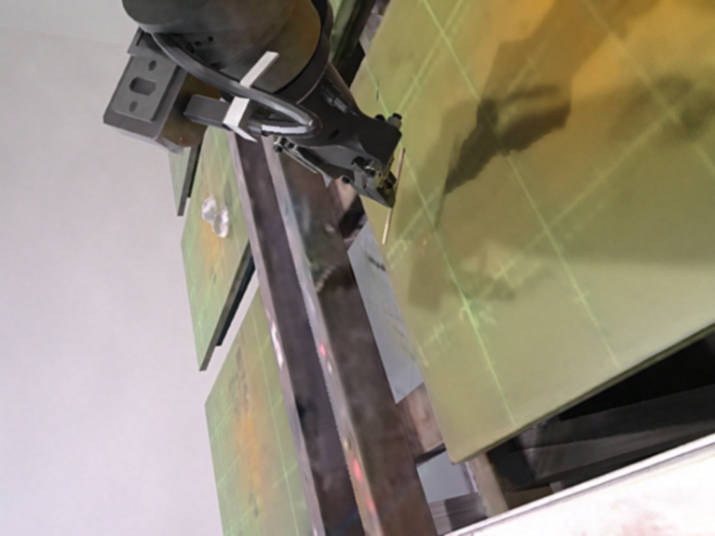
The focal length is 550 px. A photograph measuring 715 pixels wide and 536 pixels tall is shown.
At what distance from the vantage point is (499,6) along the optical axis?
0.400m

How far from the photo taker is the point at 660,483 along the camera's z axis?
26.8cm

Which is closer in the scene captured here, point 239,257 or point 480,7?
point 480,7

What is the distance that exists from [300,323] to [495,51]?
44.0 centimetres

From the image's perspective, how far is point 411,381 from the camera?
7.344 ft

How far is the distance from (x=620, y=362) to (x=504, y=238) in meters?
0.122

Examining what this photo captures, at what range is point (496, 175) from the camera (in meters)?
0.405

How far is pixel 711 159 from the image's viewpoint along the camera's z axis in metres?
0.266

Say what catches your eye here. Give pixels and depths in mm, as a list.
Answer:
- long dark beam [348,374]: 561 mm

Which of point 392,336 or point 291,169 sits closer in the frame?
point 291,169

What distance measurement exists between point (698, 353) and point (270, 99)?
95.6 centimetres

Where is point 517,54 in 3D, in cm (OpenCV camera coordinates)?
(11.2, -15.0, 38.4)

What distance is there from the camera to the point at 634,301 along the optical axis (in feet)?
0.999

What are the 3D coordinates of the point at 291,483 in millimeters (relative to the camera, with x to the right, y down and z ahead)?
(-96, 315, 802)

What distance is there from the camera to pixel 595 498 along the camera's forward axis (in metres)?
0.303

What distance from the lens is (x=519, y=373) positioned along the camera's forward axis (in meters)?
0.385

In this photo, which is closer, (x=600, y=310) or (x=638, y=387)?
(x=600, y=310)

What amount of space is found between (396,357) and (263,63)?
217.9 centimetres
